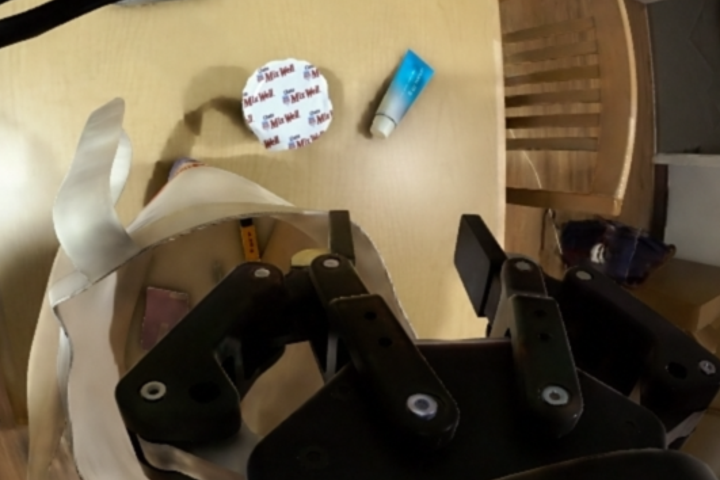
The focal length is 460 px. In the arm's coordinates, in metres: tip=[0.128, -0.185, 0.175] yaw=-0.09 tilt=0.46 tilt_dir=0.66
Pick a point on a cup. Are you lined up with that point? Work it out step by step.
Cup: at (270, 98)
Going straight down, the gripper lands at: (261, 188)
Offset right in the image ≈ 0.021 m
Offset up in the image ≈ 0.089 m
Image right, in the arm's axes = (cos(yaw), sin(yaw)) = (cos(-0.09), sin(-0.09)) = (0.996, -0.090)
Image up, in the arm's axes = (-sin(yaw), cos(yaw)) = (0.090, 0.996)
Move = offset right × image right + offset up × image up = 0.021 × (0.996, -0.090) + 0.089 × (0.090, 0.996) = (0.029, 0.087) m
Goal = tip + move = (0.128, -0.185) + (0.029, 0.087) = (0.157, -0.098) m
Distance to move = √(0.029² + 0.087²) = 0.092 m
Lined up (within 0.02 m)? 0.092 ≥ 0.02, so no
